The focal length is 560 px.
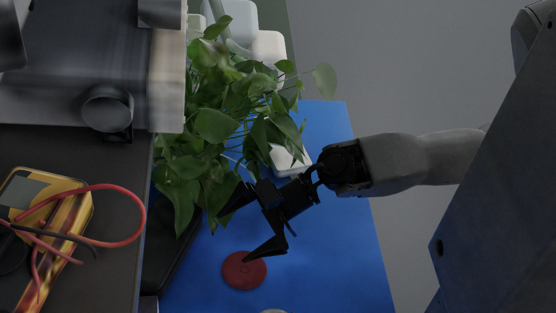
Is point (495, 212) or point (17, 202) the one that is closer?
point (17, 202)

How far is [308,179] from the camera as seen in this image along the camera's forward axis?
3.080 feet

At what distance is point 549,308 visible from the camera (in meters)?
0.65

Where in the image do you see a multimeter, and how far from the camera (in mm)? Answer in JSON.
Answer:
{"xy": [35, 233], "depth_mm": 502}

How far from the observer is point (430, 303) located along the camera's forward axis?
3.251 feet

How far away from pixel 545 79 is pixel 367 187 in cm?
42.8

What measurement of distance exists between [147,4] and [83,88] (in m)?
0.13

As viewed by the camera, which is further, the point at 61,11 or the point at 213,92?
the point at 213,92

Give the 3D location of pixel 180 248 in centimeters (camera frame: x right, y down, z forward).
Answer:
(-17.9, 16.9, 102.9)

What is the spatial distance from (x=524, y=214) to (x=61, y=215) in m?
0.47

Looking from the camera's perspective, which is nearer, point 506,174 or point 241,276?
point 506,174

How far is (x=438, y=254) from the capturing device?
32.62 inches

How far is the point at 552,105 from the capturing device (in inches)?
22.05

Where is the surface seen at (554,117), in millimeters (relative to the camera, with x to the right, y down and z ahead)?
(275, -39, 557)

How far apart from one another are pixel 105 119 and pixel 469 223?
0.47 metres

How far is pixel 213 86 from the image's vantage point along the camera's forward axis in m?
1.08

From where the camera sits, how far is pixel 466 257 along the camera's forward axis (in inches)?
28.88

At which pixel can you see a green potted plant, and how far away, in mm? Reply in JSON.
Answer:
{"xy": [203, 177], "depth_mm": 1039}

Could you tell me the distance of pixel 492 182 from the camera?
673 millimetres
